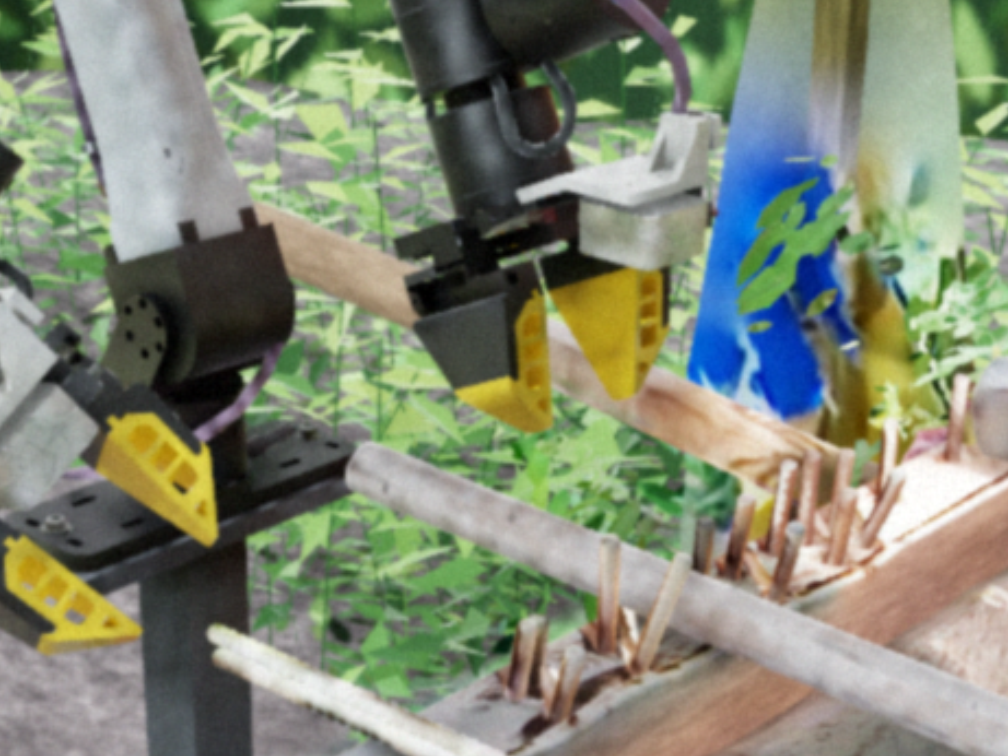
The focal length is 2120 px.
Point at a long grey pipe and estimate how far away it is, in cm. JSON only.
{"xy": [849, 665], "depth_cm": 88.1}
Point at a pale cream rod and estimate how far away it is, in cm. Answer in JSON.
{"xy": [232, 660], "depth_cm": 89.1}
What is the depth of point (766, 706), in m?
0.98
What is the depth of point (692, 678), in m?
0.92
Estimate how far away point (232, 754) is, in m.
1.21
